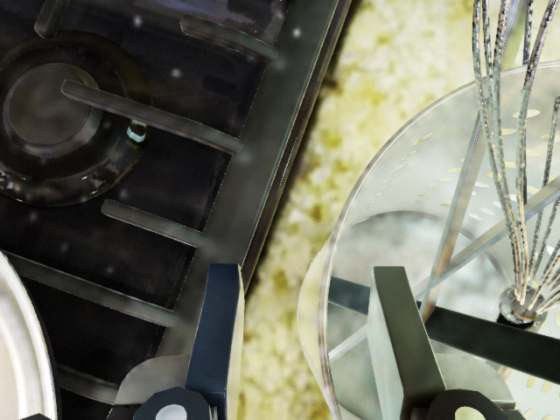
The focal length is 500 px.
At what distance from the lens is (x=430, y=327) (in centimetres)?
19.6

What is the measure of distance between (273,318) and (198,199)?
0.296ft

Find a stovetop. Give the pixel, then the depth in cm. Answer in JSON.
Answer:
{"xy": [229, 240], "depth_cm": 27.2}

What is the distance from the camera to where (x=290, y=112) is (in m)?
0.286

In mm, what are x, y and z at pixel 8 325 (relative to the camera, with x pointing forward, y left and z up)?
(253, 138, -59)

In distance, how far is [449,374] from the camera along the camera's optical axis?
8.8cm

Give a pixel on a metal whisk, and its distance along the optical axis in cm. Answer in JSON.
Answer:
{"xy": [513, 302], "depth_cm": 17.1}

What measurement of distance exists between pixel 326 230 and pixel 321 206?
14 millimetres

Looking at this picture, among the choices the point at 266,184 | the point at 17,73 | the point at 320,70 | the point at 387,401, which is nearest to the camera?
the point at 387,401

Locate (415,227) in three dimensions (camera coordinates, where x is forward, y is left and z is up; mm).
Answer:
(288, -78, -10)

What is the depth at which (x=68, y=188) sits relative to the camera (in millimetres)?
311

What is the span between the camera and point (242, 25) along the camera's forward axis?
1.082ft

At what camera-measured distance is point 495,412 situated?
7.5cm

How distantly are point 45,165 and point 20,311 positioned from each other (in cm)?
10.2

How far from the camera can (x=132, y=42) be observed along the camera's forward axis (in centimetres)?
33.6

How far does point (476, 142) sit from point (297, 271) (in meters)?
0.164

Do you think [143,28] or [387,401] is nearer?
[387,401]

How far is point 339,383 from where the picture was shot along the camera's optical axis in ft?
0.893

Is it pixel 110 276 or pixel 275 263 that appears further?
pixel 110 276
